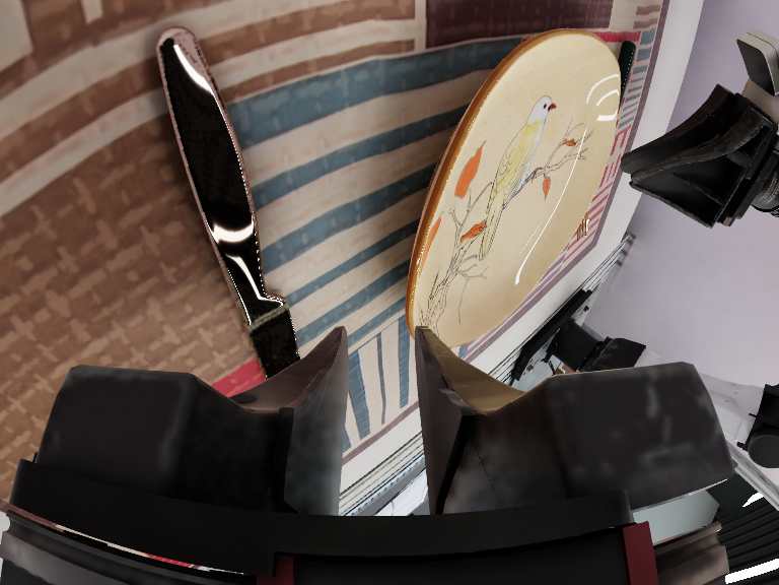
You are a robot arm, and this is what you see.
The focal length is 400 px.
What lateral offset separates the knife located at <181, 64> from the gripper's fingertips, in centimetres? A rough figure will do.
5 centimetres left, more or less.
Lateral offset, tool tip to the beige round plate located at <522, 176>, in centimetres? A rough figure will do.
I'd say 8 centimetres right.
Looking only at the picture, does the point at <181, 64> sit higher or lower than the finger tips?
The point at <181, 64> is higher in the picture.
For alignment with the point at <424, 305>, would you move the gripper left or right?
Right, I think.
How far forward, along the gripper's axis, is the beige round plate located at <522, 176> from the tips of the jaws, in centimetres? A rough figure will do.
Looks like 11 centimetres.
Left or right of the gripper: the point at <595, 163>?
Right, no doubt.
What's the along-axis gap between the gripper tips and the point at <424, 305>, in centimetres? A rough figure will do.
About 4 centimetres along the axis.
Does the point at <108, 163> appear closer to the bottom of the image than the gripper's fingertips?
No.
